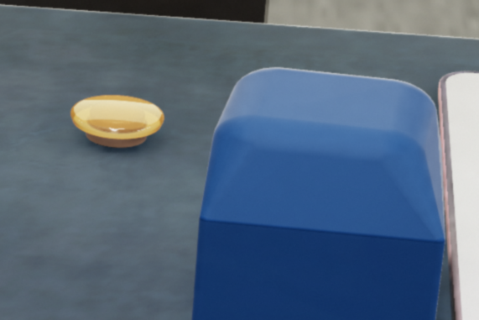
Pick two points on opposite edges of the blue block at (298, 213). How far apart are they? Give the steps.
True span ~ 6.3 cm
Opposite edges: (201, 204), (444, 227)
Span in the image = sqrt((444 - 201)**2 + (227 - 204)**2) = 244 px
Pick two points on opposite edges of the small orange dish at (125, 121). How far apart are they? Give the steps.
True span ~ 2.8 cm
Opposite edges: (73, 121), (163, 121)
Span in the image = 163 - 73 = 90 px
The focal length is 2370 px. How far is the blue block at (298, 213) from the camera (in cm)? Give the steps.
Depth = focal length * true span / span in the image = 2370 * 6.3 / 244 = 61.2 cm
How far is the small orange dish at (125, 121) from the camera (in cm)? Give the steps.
Depth = focal length * true span / span in the image = 2370 * 2.8 / 90 = 73.7 cm
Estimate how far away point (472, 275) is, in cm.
66.4
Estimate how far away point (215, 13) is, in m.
0.981
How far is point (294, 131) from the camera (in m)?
0.612
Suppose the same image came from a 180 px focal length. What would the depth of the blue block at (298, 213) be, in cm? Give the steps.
Depth = focal length * true span / span in the image = 180 * 6.3 / 244 = 4.6 cm
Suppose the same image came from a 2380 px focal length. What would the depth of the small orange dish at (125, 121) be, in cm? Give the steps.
Depth = focal length * true span / span in the image = 2380 * 2.8 / 90 = 74.0 cm
